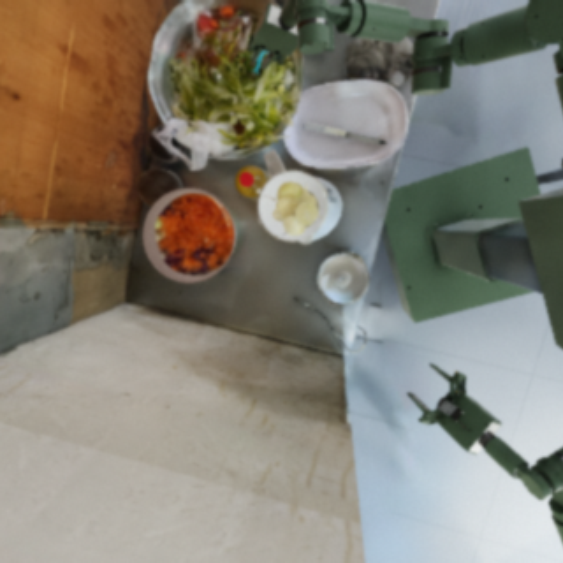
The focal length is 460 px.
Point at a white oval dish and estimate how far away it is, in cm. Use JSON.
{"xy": [352, 102], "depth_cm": 126.6}
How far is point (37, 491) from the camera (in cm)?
53.8
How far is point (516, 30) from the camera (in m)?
0.778
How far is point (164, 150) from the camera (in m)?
1.298
